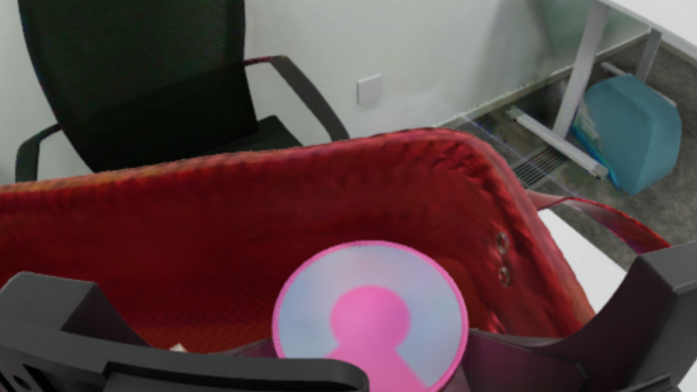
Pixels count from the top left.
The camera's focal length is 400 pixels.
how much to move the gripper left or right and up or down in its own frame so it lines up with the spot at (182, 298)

left: 121 mm / down: 56 mm

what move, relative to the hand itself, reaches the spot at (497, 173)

right: 72 mm / up: 38 mm / forward: 73 mm

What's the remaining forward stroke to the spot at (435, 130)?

roughly 100 mm

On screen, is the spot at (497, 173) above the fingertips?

yes

